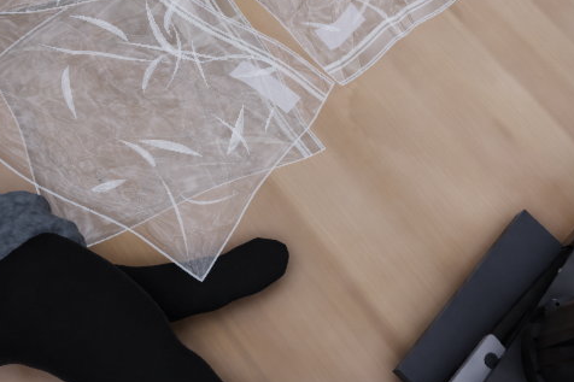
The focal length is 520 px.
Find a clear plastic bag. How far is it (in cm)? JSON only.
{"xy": [144, 106], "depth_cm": 28.7}
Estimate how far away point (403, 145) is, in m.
0.361
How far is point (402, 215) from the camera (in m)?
0.336
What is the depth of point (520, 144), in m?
0.394
